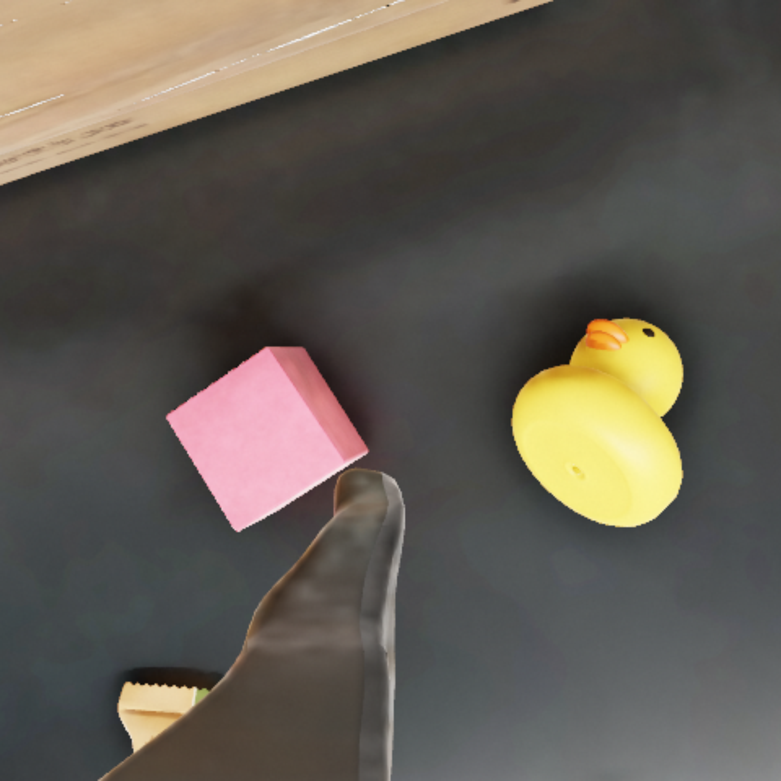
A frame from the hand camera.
How far ahead of the fingertips is the yellow rubber duck, measured along the gripper's pointing direction? Round it. Use a full sentence. Answer: Along the tool axis, the yellow rubber duck sits beyond the tool tip by 13 cm.
What left/right and up/down correction puts the spot at pixel (163, 698) dead ahead of the jaws? Round it. Use a full sentence. Answer: You point straight at the spot at pixel (163, 698) after moving 10 cm left and 16 cm down.
Which sits nearest the claw tips: the bright pink cube block or the spot at pixel (280, 139)? Use a full sentence. Answer: Out of the bright pink cube block and the spot at pixel (280, 139), the TCP is closer to the bright pink cube block.
